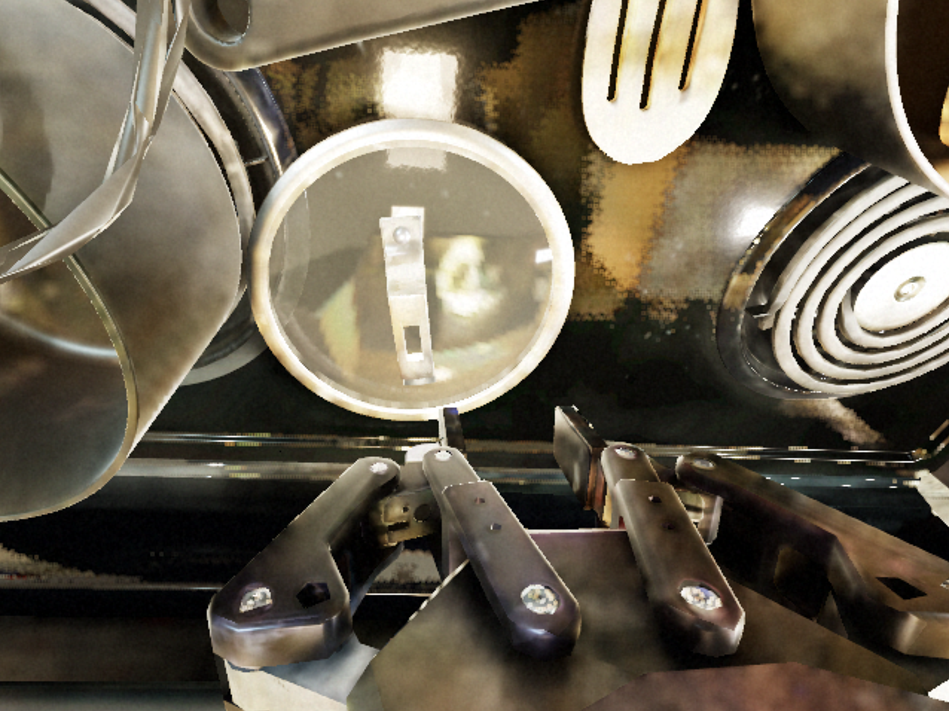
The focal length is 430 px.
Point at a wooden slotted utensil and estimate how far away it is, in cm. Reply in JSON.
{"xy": [649, 134], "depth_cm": 19.0}
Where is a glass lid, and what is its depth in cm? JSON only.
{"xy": [463, 262], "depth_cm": 21.4}
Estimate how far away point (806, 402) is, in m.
0.298
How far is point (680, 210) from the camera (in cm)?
21.9
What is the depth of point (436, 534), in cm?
12.2
